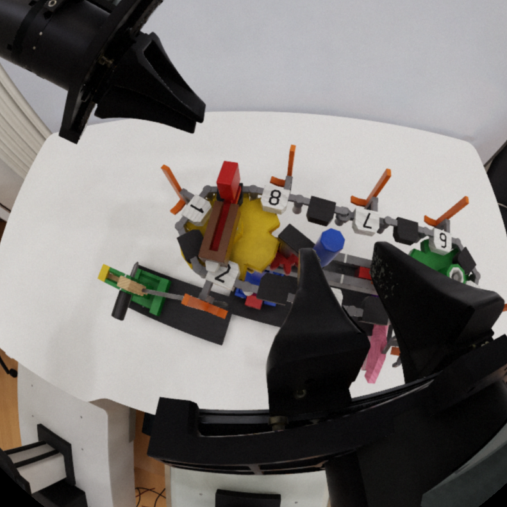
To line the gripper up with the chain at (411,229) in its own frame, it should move 90 millimetres right and 18 millimetres down.
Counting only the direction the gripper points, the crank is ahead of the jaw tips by 11 millimetres.
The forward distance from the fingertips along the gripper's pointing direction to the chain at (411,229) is 61 millimetres.
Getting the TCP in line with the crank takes 5 millimetres left and 1 millimetre up.
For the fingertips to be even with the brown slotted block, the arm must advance 40 millimetres.
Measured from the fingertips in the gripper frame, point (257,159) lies 37 millimetres left, 20 millimetres down and 335 millimetres forward.
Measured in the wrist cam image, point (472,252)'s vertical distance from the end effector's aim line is 131 millimetres down.
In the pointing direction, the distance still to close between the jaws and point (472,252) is 165 millimetres.
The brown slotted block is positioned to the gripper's left.
